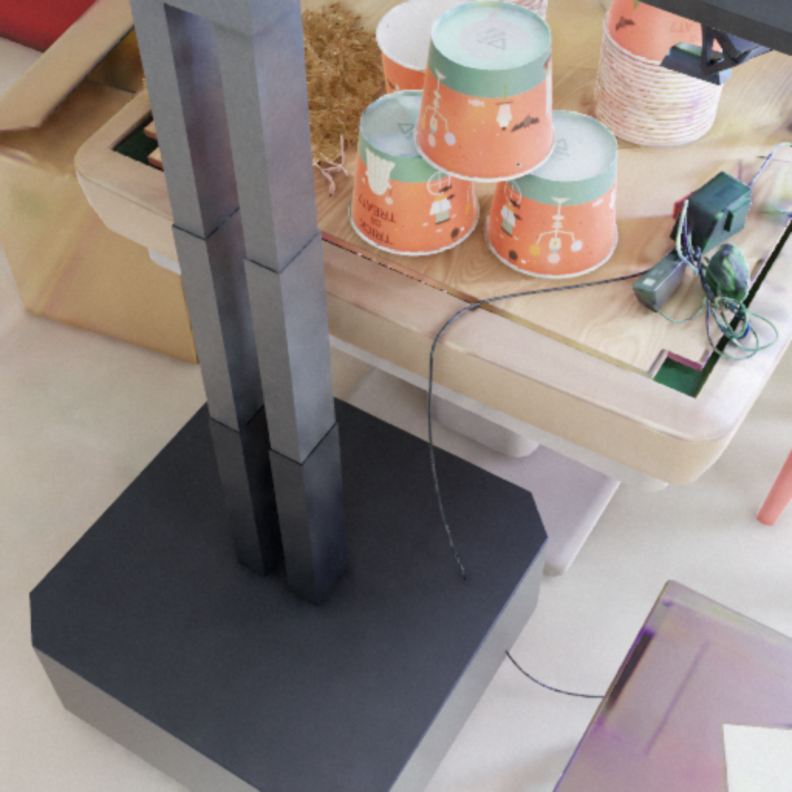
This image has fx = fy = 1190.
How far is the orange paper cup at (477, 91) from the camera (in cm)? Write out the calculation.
True span ~ 14.2 cm
Endpoints: (422, 91), (552, 91)
Apparent span = 552 - 422 = 130 px
Distance from the camera = focal length * true span / apparent span = 1190 * 14.2 / 130 = 130.0 cm
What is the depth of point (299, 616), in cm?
171.1
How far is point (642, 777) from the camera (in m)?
1.365
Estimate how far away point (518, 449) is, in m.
2.094
